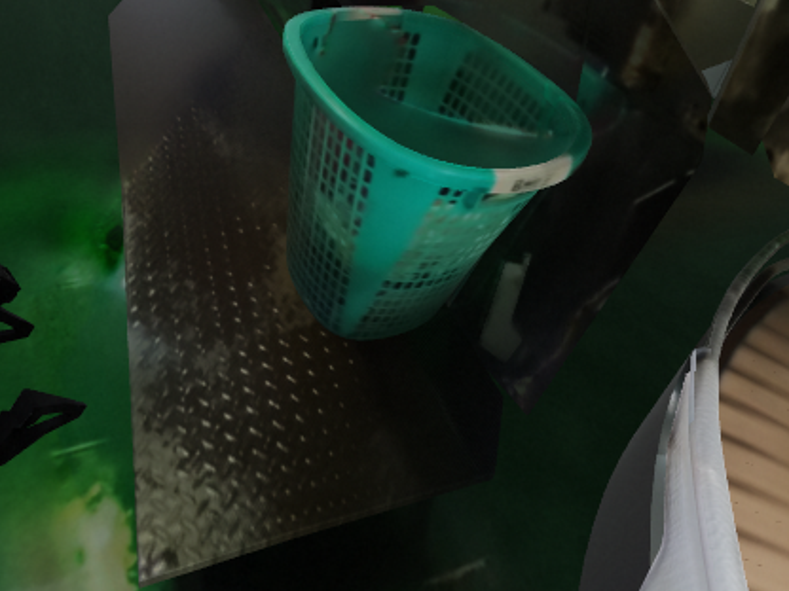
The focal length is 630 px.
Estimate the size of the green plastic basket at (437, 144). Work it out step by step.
True span ≈ 47.0 cm
Edges: (435, 15), (441, 306)
Span in pixels = sqrt((441 - 435)^2 + (306 - 15)^2) = 291 px
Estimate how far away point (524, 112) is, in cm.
91.1
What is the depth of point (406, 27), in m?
1.02
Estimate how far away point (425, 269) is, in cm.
79.5
